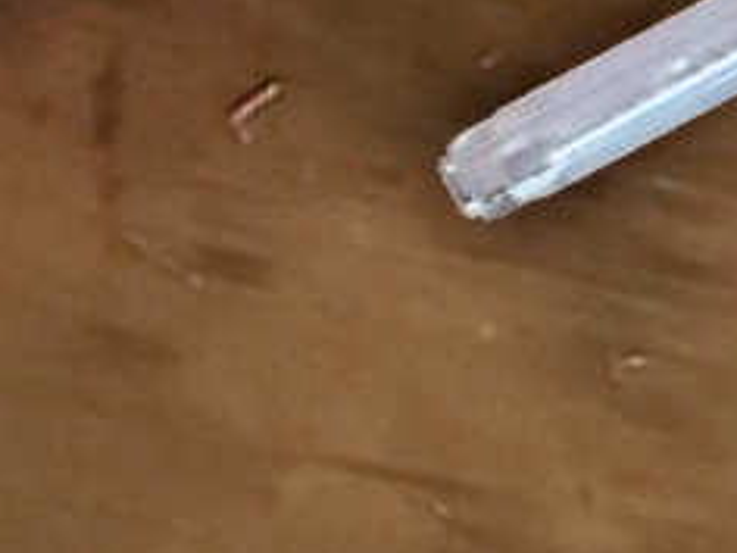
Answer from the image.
measured depth of the clear screwdriver at (644, 70):
0.238 meters.
the point at (501, 326) distance to camera:
0.253 meters.
estimated depth of the point at (576, 335):
0.253 meters.
